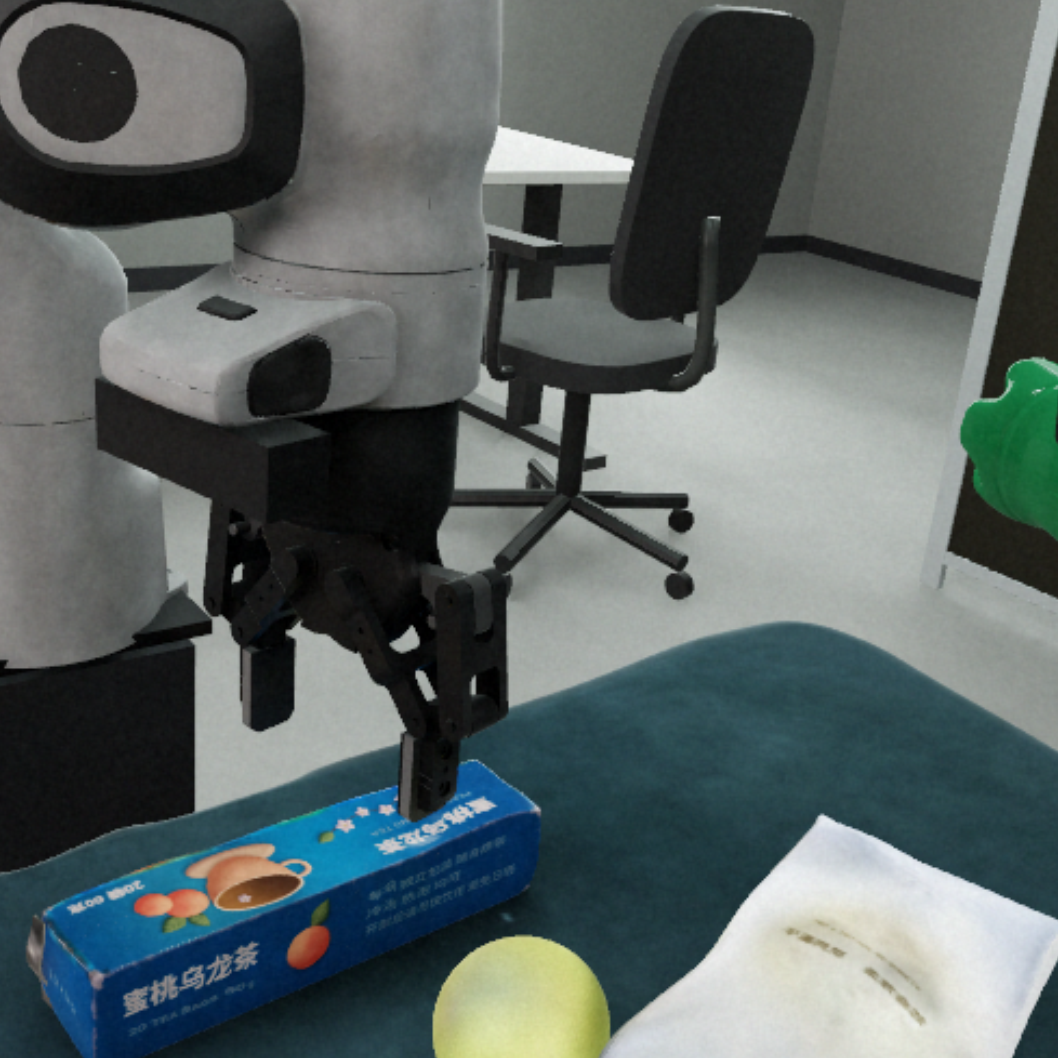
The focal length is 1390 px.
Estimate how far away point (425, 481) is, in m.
0.493
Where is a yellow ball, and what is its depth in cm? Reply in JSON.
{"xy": [535, 1000], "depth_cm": 50.0}
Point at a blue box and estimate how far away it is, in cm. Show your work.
Pixel: (362, 881)
Endpoints: (47, 1002), (527, 796)
Apparent size = √((527 − 47)² + (1002 − 796)²) = 522 px
Physical size ≈ 21.4 cm
Distance from the camera = focal length × physical size ÷ apparent size = 1390 × 21.4 ÷ 522 = 57.0 cm
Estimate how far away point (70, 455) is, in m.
0.770
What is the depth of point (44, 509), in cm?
77.1
